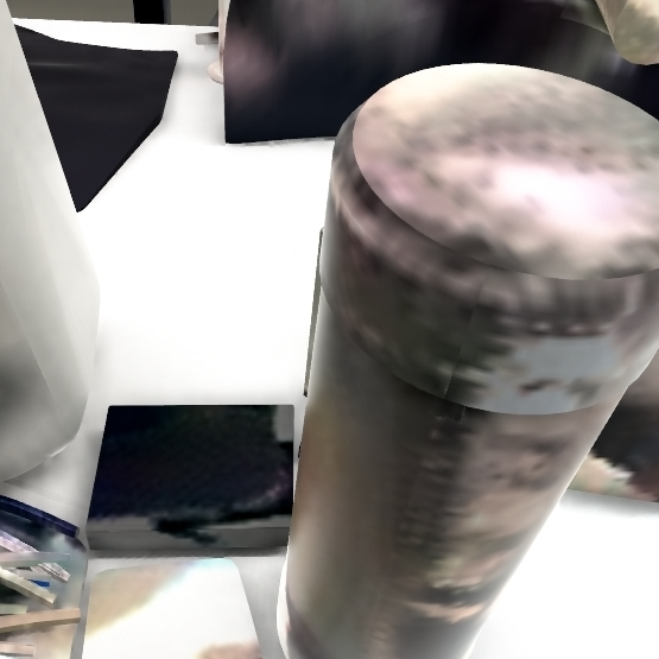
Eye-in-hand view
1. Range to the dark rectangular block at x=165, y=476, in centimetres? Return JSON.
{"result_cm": 29.8}
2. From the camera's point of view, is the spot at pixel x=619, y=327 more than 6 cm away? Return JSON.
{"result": true}
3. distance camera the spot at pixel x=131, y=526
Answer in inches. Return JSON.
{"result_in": 11.1}
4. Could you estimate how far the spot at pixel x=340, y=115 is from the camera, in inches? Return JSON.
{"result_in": 19.1}
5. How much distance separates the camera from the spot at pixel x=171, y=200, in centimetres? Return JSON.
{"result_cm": 43.9}
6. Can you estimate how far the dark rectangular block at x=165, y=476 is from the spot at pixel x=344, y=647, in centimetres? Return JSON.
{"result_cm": 10.5}
